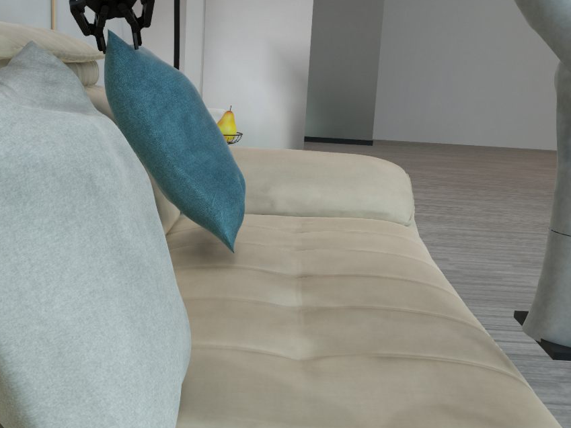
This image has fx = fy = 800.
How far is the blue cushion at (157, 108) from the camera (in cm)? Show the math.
True span ≈ 40.0 cm
Endpoints: (107, 30), (237, 233)
Span in the image = √((237 - 107)² + (233 - 30)²) = 241 px
Distance = focal length · true span / span in the image = 800 · 40.0 / 241 = 132.8 cm
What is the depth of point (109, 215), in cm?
61.4
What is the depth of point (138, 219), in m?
0.663
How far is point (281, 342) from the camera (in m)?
1.052
